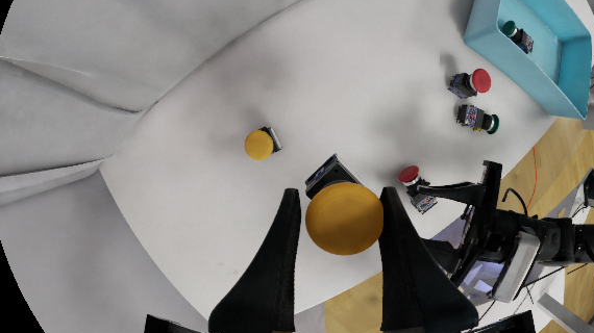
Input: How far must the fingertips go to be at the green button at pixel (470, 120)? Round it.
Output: 33 cm
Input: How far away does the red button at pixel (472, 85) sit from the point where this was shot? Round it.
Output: 32 cm
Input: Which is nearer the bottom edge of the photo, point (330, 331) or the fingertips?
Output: point (330, 331)
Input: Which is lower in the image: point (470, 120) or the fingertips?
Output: the fingertips
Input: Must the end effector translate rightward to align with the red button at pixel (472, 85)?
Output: yes
